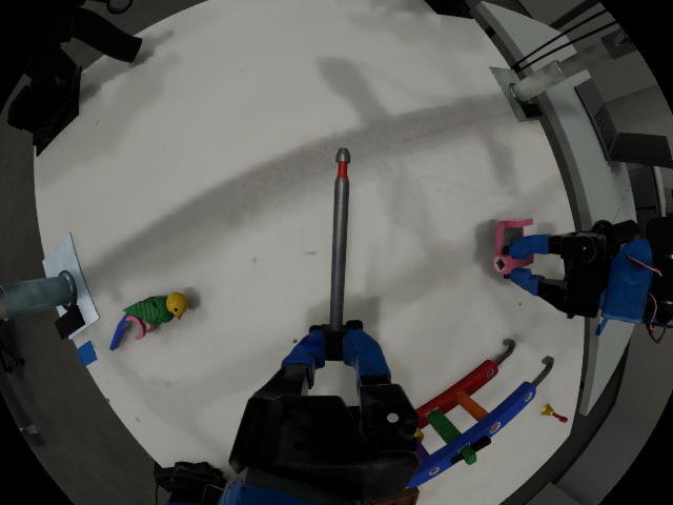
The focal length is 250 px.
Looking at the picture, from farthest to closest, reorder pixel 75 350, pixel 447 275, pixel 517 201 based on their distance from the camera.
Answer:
pixel 75 350 → pixel 517 201 → pixel 447 275

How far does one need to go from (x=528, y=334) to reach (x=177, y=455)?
0.511 meters

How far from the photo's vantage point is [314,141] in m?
0.221

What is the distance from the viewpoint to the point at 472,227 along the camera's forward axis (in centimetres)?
25.6

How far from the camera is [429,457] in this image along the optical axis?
17.3 centimetres

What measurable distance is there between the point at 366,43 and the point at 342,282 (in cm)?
28.8

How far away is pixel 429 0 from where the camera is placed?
0.244 metres

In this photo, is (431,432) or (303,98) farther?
(431,432)

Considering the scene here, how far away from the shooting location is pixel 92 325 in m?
0.176

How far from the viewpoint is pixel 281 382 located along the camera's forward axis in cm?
10.4

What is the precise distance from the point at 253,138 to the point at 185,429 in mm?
323

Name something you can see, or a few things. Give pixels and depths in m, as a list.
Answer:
- orange peg [468,402]: 0.222 m
- pin [338,269]: 0.138 m
- red bar [475,381]: 0.248 m
- green bar [447,436]: 0.191 m
- toy bird [171,306]: 0.171 m
- blue bar [524,397]: 0.181 m

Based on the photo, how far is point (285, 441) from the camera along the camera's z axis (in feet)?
0.205

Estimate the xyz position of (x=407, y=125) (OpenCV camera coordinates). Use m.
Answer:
(0.077, -0.137, 0.239)

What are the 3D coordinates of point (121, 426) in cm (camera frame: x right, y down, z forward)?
(-118.8, 96.1, 76.9)

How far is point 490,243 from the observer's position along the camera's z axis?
0.861 ft

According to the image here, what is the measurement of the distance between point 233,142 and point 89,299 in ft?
0.761

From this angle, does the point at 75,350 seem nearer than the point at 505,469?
No
